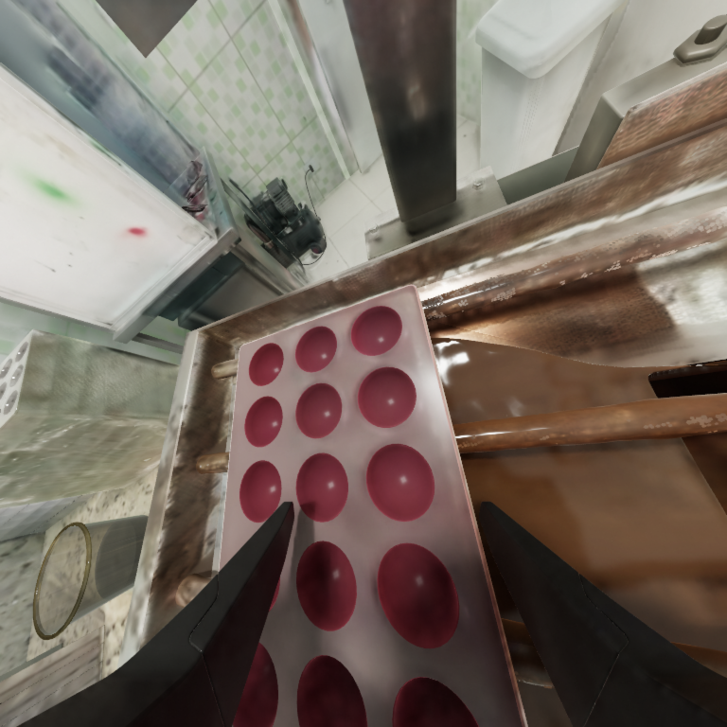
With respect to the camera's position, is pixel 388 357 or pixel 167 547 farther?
pixel 167 547

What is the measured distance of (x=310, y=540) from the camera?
4.18 inches

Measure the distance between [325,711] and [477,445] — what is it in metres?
0.129

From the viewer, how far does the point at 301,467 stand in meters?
0.120

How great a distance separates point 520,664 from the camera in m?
0.086

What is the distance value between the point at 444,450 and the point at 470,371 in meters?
0.078

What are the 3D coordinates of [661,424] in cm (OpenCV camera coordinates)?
(12.1, 2.5, 9.1)

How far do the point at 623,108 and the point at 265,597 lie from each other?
0.268 m

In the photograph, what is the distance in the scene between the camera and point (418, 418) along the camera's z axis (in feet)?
0.339

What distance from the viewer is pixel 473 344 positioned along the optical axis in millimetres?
157

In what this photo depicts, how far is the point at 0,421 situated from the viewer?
264 millimetres

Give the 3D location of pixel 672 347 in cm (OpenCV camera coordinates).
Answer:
(17.3, -0.9, 12.5)

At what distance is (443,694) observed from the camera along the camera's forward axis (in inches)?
3.41

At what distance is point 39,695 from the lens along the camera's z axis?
0.346 m

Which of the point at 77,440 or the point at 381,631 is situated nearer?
the point at 381,631

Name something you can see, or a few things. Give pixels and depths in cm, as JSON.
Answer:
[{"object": "smoky clear tub", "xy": [79, 550], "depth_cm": 42.3}]

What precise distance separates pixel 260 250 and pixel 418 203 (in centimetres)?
126.4

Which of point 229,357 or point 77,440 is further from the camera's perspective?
point 77,440
